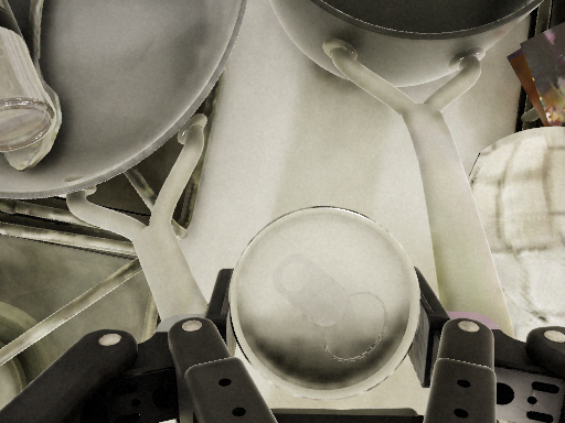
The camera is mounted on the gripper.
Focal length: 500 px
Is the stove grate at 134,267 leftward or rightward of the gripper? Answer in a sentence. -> Horizontally, the stove grate at 134,267 is offset from the gripper to the left.
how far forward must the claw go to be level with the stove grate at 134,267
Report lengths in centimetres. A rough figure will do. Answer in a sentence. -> Depth-wise, along the approach, the stove grate at 134,267 lies in front of the fingers by 8 centimeters.
